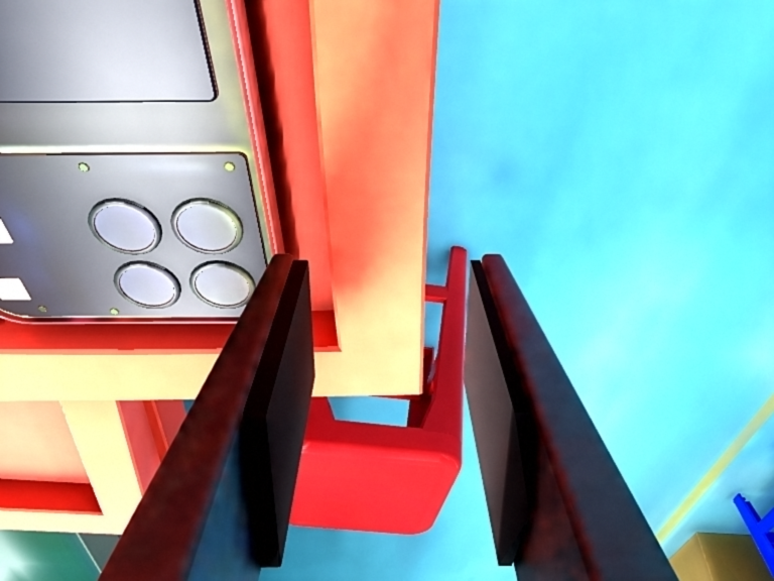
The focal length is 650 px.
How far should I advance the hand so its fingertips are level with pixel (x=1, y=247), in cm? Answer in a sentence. Along where the gripper points, the separation between its tips and pixel (x=1, y=247) is 1.7 centimetres.
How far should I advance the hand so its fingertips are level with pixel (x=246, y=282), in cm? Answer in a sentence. Along where the gripper points, the separation between its tips and pixel (x=246, y=282) is 1.9 centimetres.
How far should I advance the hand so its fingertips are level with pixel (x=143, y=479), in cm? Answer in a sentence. Along where the gripper points, the separation between its tips and pixel (x=143, y=479) is 9.3 centimetres.
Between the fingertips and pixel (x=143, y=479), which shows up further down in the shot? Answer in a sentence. In the shot, pixel (x=143, y=479) appears further down.
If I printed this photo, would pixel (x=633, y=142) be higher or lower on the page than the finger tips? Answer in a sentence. In the photo, pixel (x=633, y=142) appears higher than the finger tips.
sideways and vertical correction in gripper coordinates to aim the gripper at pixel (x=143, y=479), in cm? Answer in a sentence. In the tool frame, pointing the fingers straight at pixel (x=143, y=479) calls for a shift of 10.3 centimetres to the left and 12.7 centimetres down.
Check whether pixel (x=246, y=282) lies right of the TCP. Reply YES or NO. NO
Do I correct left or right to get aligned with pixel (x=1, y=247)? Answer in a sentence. To center on pixel (x=1, y=247), the arm must translate left.
